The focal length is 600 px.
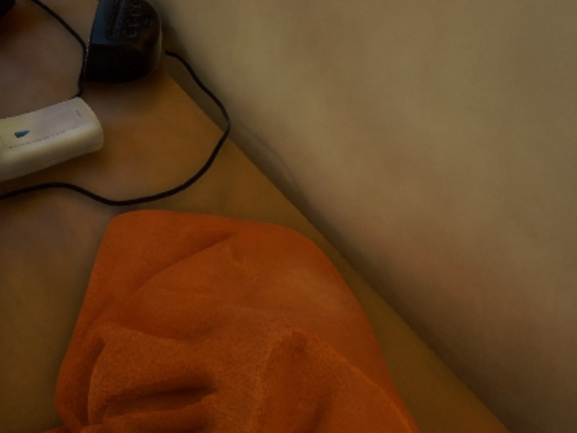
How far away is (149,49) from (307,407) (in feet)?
1.221

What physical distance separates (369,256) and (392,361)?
9.8 centimetres

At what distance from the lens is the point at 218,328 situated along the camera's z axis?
11.30 inches

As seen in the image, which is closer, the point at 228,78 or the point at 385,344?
the point at 385,344

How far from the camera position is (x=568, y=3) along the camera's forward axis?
0.255m

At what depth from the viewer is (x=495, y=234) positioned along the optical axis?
0.353 metres

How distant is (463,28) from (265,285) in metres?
0.174

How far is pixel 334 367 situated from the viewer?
0.284 meters

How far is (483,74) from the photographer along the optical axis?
308mm

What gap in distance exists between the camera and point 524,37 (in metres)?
0.279

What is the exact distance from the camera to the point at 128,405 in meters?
0.283

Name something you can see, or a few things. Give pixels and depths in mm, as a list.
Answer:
- black cable [215,154]: 458 mm
- black alarm clock [129,34]: 537 mm

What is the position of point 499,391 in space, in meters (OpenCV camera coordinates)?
(0.152, 0.126, 0.419)

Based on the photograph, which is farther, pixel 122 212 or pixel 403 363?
pixel 122 212

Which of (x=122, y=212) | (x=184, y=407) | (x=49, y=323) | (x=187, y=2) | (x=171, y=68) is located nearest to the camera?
(x=184, y=407)

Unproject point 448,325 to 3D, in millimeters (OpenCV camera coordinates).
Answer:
(118, 80, 432)

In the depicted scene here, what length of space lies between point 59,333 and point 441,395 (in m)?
0.252

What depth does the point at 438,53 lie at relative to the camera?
1.072 feet
